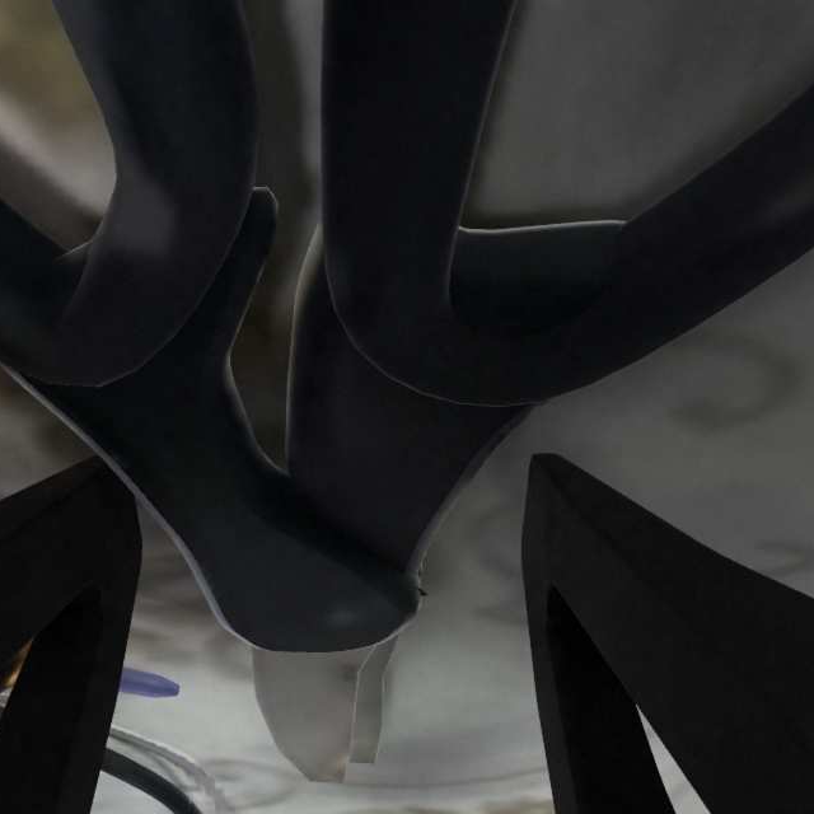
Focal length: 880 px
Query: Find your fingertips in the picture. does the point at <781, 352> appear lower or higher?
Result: The point at <781, 352> is higher in the picture.
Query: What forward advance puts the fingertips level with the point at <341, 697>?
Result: 1.3 centimeters forward.
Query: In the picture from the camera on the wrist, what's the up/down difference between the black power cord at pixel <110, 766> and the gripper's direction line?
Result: Around 8.8 centimeters down, I think.
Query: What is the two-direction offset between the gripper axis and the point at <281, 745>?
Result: It's 1.1 centimeters left and 6.9 centimeters down.
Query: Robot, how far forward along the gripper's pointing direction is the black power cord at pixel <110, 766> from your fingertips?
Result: The black power cord at pixel <110, 766>: 3.1 centimeters.
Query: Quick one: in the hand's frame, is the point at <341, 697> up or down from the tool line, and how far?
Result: It's 4.7 centimeters down.
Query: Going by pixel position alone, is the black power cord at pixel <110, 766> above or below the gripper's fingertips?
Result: The black power cord at pixel <110, 766> appears below the gripper's fingertips in the picture.
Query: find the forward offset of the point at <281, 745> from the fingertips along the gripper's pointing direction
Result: About 2.1 centimeters.
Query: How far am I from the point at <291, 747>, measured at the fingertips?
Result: 7.4 centimeters in a straight line.
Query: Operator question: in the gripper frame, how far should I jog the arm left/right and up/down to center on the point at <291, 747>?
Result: You'd move 1.0 centimeters left and 7.0 centimeters down.
